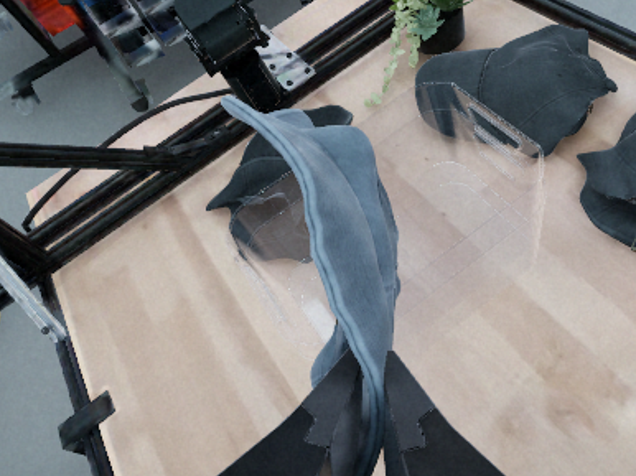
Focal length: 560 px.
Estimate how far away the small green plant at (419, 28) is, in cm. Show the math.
Real size ~ 9.2 cm
Endpoints: (394, 15), (454, 48)
Apparent size = sqrt((454 - 394)**2 + (48 - 15)**2) = 68 px
Distance from the camera = focal length * real size / apparent size = 560 * 9.2 / 68 = 75.8 cm
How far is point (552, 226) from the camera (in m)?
0.562
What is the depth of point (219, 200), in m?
0.691
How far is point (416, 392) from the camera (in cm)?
13.0
